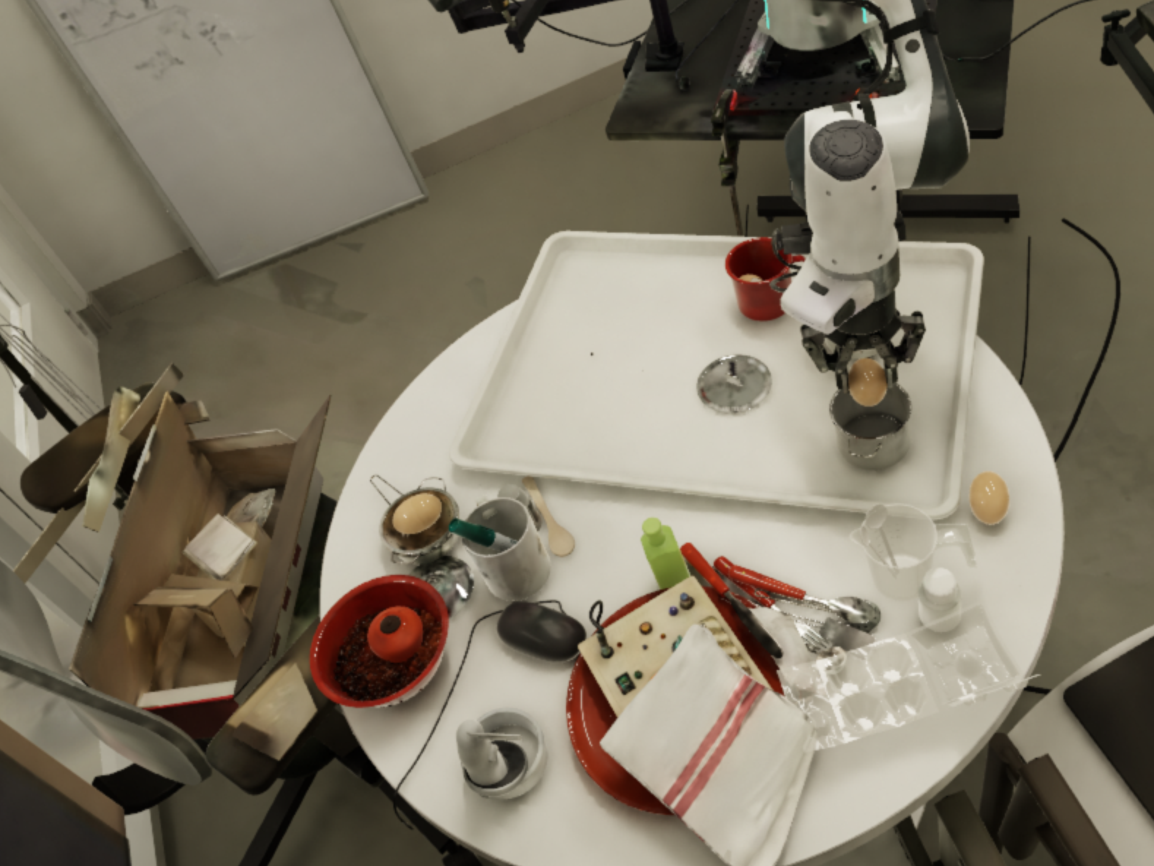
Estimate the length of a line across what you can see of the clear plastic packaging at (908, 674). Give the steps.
True size ≈ 8.9 cm
Opposite edges: (895, 636), (923, 717)
Apparent size = √((923 - 895)² + (717 - 636)²) = 86 px
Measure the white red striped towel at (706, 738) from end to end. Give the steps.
True size ≈ 18.9 cm
Opposite edges: (645, 685), (794, 813)
Apparent size = √((794 - 645)² + (813 - 685)²) = 196 px
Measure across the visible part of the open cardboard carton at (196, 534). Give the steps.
True size ≈ 34.3 cm
Opposite edges: (83, 478), (299, 585)
Apparent size = √((299 - 83)² + (585 - 478)²) = 241 px
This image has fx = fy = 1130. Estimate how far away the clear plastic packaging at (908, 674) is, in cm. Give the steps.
Depth = focal length × true size / apparent size = 1130 × 8.9 / 86 = 116.9 cm
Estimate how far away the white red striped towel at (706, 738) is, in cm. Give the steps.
Depth = focal length × true size / apparent size = 1130 × 18.9 / 196 = 109.0 cm
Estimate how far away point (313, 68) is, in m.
2.812
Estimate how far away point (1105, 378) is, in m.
2.294
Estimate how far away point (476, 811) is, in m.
1.184
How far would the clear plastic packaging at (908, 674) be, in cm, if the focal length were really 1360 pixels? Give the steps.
Depth = focal length × true size / apparent size = 1360 × 8.9 / 86 = 140.7 cm
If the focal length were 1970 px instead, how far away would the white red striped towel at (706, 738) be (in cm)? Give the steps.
Depth = focal length × true size / apparent size = 1970 × 18.9 / 196 = 190.0 cm
